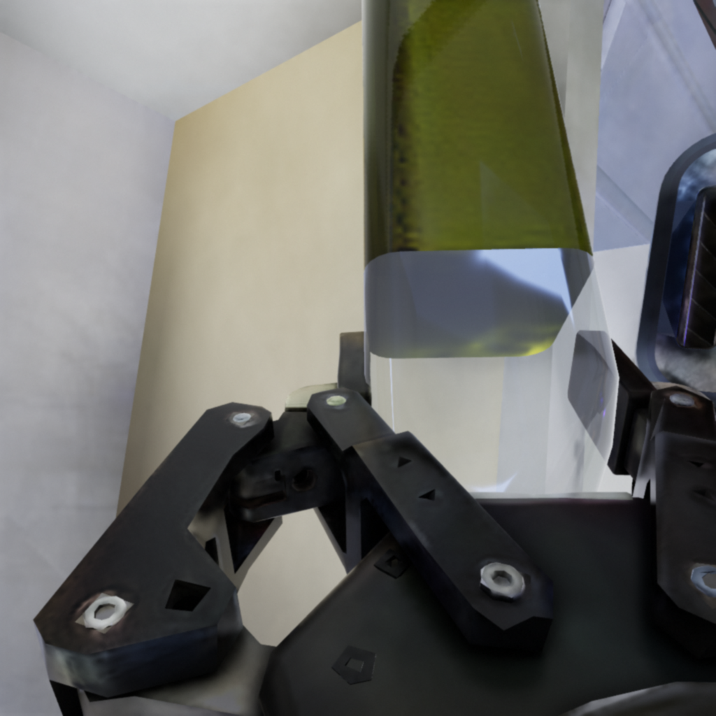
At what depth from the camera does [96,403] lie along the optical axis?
402 mm

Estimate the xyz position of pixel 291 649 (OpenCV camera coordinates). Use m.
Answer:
(-0.008, 0.035, 0.073)

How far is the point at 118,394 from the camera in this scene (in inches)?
16.29

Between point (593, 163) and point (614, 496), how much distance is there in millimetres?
191

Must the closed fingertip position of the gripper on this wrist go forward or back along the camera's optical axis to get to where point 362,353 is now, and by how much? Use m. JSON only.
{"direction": "back", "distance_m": 0.023}

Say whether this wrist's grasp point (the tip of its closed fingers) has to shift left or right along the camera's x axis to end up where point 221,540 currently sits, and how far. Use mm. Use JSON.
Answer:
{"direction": "left", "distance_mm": 54}

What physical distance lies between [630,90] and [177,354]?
0.90 m

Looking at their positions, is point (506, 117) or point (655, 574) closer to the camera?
point (655, 574)

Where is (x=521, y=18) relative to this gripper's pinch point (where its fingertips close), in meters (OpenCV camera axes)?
(0.018, -0.100, 0.008)

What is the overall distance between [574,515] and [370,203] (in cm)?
9.3

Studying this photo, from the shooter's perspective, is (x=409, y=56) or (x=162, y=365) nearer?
(x=409, y=56)

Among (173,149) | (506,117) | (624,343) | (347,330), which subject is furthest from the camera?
(624,343)

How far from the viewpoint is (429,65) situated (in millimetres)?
174

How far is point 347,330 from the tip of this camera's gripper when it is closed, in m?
0.12

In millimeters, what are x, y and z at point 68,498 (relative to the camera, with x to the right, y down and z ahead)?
(-184, 90, 388)

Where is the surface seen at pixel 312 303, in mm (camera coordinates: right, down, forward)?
(-23, -28, 312)

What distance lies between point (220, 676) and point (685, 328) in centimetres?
49.9

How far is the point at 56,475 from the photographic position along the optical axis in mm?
383

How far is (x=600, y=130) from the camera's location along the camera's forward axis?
94.1 centimetres

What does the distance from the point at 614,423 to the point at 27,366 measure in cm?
34.9

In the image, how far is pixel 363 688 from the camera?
6.8 centimetres

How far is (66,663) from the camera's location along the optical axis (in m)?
0.07

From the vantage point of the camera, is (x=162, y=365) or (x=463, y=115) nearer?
(x=463, y=115)

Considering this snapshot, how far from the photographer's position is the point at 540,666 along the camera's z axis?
0.07 meters

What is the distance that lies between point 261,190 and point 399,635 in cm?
32.2

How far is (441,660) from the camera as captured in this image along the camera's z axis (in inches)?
2.82

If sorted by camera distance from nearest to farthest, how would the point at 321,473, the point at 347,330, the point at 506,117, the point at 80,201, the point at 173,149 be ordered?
the point at 321,473
the point at 506,117
the point at 347,330
the point at 80,201
the point at 173,149
